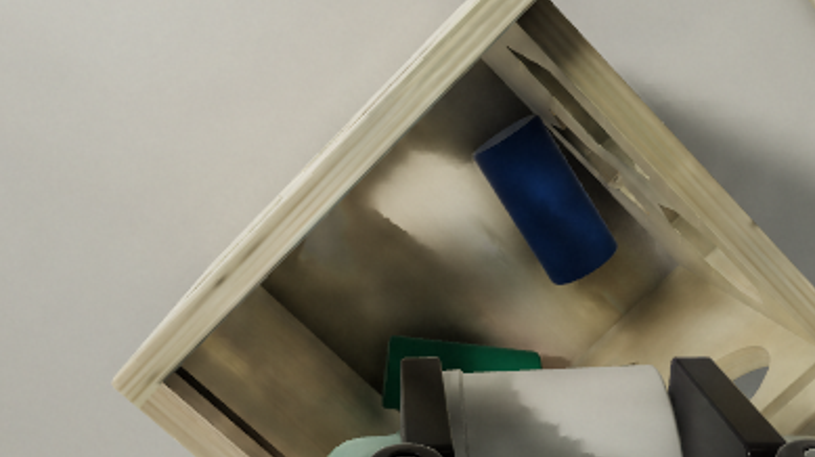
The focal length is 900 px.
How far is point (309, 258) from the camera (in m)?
0.35
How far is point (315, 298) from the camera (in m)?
0.35
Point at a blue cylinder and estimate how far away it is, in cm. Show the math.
Pixel: (545, 198)
Endpoints: (501, 130), (590, 272)
Apparent size = √((590 - 501)² + (272 - 130)²) = 168 px
Real size ≈ 6.1 cm
Depth = focal length · real size / apparent size = 900 · 6.1 / 168 = 32.7 cm
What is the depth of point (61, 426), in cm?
36.7
